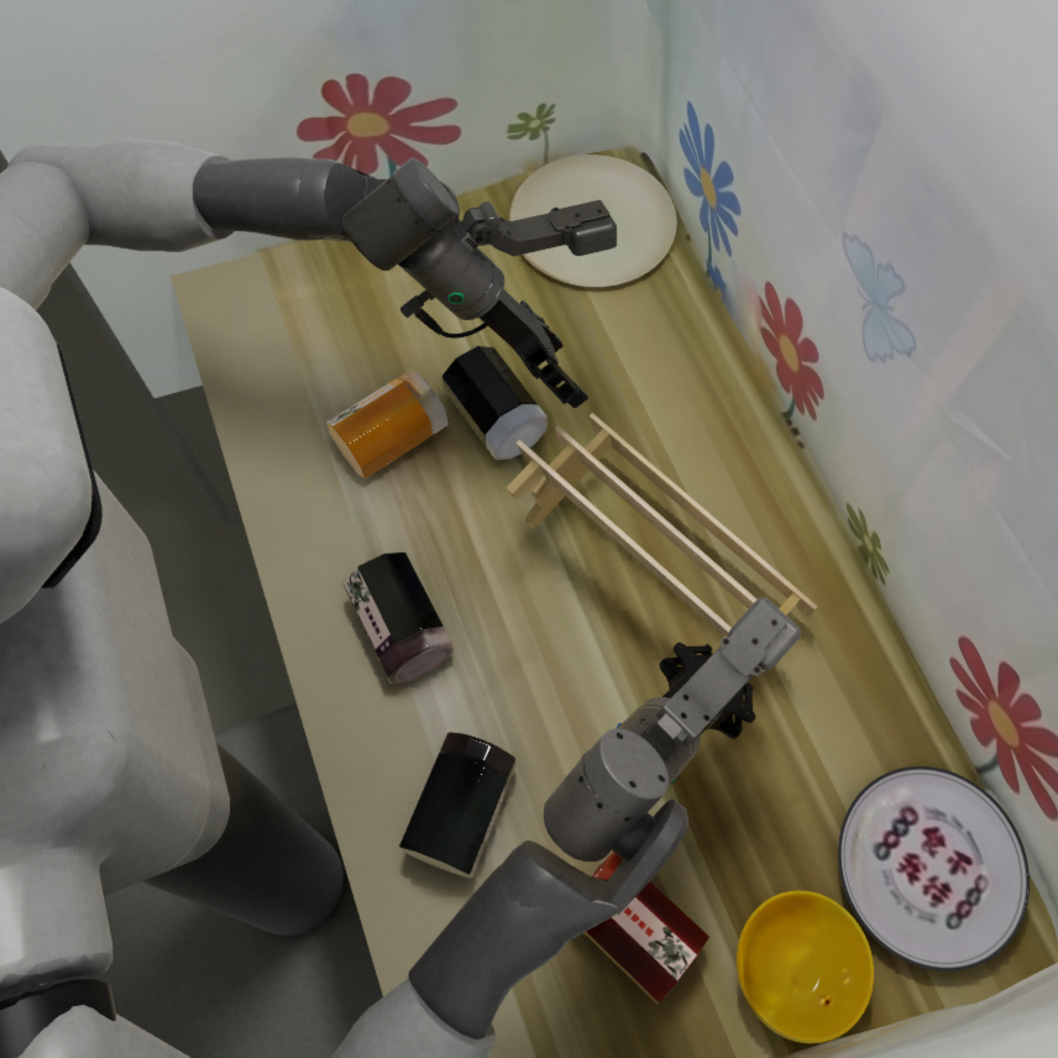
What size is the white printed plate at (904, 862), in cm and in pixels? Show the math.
Real span ≈ 17.9 cm
Endpoints: (868, 933), (998, 804)
Apparent span = √((998 - 868)² + (933 - 804)²) = 183 px
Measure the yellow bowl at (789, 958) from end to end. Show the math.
Real span ≈ 12.1 cm
Endpoints: (736, 967), (873, 967)
Apparent span = 873 - 736 = 137 px
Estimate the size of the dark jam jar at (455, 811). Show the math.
Real span ≈ 10.1 cm
Endpoints: (434, 866), (475, 761)
Apparent span = √((475 - 434)² + (866 - 761)²) = 113 px
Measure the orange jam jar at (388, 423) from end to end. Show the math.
Real span ≈ 10.5 cm
Endpoints: (342, 452), (419, 404)
Apparent span = √((419 - 342)² + (452 - 404)²) = 91 px
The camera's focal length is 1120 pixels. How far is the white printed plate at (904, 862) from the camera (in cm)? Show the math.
Distance = focal length · real span / apparent span = 1120 · 17.9 / 183 = 109.6 cm
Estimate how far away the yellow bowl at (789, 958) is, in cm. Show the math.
Distance = focal length · real span / apparent span = 1120 · 12.1 / 137 = 98.9 cm
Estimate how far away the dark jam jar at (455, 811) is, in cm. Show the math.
Distance = focal length · real span / apparent span = 1120 · 10.1 / 113 = 100.1 cm
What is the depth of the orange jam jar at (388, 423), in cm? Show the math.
Distance = focal length · real span / apparent span = 1120 · 10.5 / 91 = 129.2 cm
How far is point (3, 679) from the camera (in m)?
0.551
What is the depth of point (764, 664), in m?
0.827
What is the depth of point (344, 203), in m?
0.919
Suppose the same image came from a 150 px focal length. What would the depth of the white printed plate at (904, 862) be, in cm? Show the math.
Distance = focal length · real span / apparent span = 150 · 17.9 / 183 = 14.7 cm
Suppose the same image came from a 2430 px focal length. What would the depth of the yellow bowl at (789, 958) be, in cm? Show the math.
Distance = focal length · real span / apparent span = 2430 · 12.1 / 137 = 214.6 cm
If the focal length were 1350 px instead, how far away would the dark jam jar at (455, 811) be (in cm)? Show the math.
Distance = focal length · real span / apparent span = 1350 · 10.1 / 113 = 120.7 cm
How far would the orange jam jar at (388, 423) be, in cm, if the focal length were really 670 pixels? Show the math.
Distance = focal length · real span / apparent span = 670 · 10.5 / 91 = 77.3 cm
